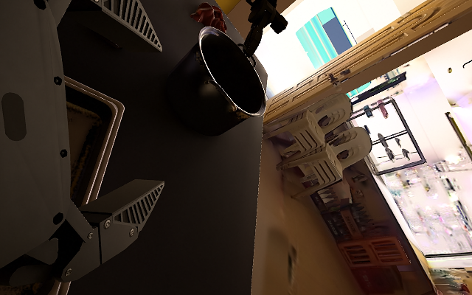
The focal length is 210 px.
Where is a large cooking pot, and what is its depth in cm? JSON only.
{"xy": [207, 75], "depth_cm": 48.1}
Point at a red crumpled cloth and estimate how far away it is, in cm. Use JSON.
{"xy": [203, 9], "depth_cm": 89.1}
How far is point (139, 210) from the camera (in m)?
0.149
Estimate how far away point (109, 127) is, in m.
0.354
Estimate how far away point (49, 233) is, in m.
0.068
